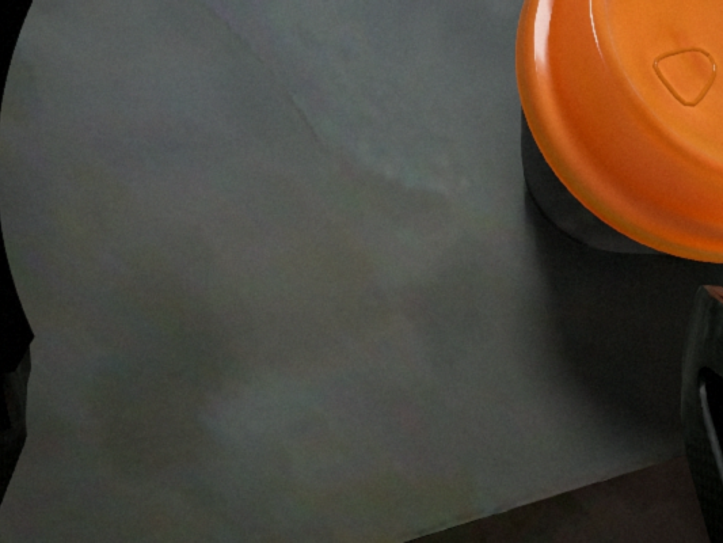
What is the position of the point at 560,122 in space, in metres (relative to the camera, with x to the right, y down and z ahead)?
(0.042, -0.031, 0.161)

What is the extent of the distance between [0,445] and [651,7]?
13.6cm

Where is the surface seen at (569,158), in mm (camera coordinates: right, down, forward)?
(43, -24, 160)

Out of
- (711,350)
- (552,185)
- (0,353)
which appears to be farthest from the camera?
(552,185)

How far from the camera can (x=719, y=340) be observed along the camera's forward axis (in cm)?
9.6

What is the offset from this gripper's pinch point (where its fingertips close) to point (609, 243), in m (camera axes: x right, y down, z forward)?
(0.067, -0.015, 0.091)

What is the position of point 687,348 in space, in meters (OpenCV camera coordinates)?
(0.047, 0.011, 0.110)

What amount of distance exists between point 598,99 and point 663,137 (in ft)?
0.049

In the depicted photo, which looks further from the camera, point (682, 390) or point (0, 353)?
point (682, 390)

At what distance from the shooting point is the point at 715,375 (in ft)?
0.332

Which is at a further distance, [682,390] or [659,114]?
[659,114]

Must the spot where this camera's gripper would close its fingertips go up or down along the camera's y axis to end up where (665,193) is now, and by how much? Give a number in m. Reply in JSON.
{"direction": "up", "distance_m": 0.024}

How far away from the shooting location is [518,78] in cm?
16.8

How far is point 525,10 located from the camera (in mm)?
170

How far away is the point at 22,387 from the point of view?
0.112 m

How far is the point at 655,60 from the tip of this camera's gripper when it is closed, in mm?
83

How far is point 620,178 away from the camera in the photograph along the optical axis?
0.158m

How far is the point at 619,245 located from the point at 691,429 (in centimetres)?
9.9

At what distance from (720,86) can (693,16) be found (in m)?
0.015

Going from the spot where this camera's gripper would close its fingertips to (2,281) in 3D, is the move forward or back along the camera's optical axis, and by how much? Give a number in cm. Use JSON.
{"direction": "back", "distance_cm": 9.3}

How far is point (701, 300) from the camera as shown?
0.104 metres

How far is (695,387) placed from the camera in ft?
0.334

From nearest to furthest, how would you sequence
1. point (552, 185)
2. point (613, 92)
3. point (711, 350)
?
point (711, 350) → point (613, 92) → point (552, 185)

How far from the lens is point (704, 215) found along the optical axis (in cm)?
15.4

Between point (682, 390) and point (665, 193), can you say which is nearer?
point (682, 390)

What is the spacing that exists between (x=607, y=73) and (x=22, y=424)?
11.5 centimetres
